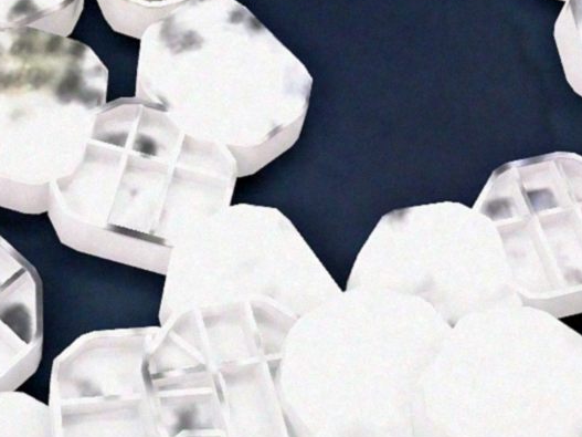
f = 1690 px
1. What is the Euclidean distance between pixel <537, 132> and pixel <57, 361> (inches)? Leave out the unit.
6.3
2. How far does the camera sit from pixel <562, 294> (inches)? Leave out the unit.
16.7
3. Estimate the distance between the camera and pixel <69, 145>. Use inches. Leave out the unit.
16.6
4. Camera-to-pixel <57, 361> range (inches)? Leave out the unit.
14.8
5. How far is pixel <60, 336> from pixel <69, 145> (inches)? Leave out the unit.
1.9
6. How far is pixel <537, 132> from me, looking through this camera (inches)? Leave out the unit.
18.4
7. Work out how far pixel <44, 378> is from the camera's viewpoint. Use inches. Leave out the unit.
16.1
8. Give me the direct distance from pixel <44, 378> to pixel <562, 294>. Use inches. Leave out the unit.
5.1
